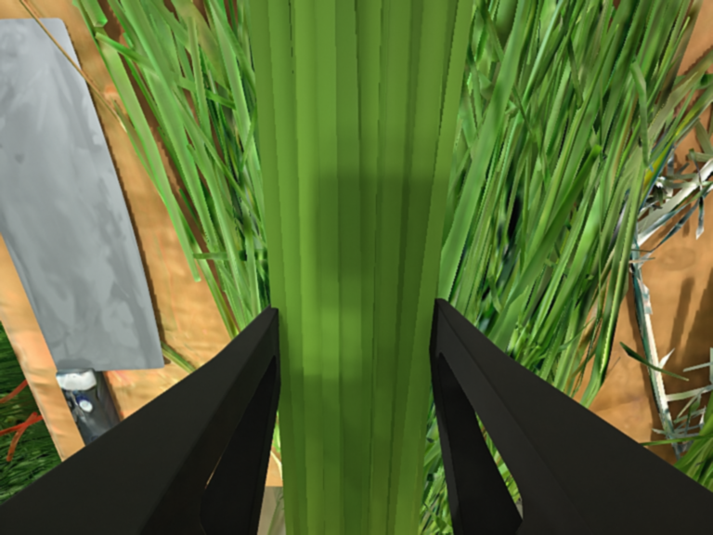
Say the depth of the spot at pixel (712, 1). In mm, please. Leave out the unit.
169
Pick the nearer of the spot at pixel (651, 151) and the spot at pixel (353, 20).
spot at pixel (353, 20)
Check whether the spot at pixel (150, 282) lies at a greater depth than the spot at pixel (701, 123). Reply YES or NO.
YES.
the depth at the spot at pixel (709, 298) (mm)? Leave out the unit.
222
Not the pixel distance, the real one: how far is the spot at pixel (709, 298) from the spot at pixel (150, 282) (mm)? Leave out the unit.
307
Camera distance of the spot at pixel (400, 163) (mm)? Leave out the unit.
93
